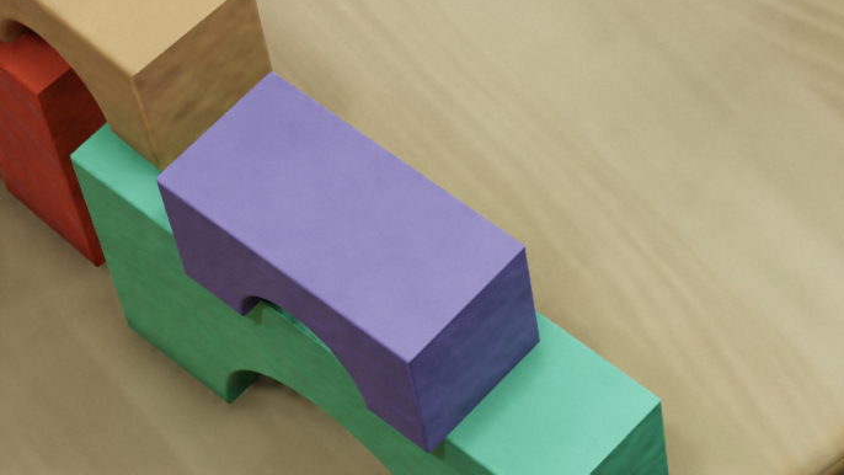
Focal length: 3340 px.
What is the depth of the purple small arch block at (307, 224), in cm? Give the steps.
Actual size ≈ 8.4 cm
Edge pixels: (195, 141), (508, 373)
Apparent size = sqrt((508 - 195)^2 + (373 - 141)^2) = 390 px
Distance from the camera = focal length * actual size / apparent size = 3340 * 8.4 / 390 = 71.9 cm
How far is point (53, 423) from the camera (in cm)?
81.5
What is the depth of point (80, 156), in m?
0.77
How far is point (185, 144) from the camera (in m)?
0.76
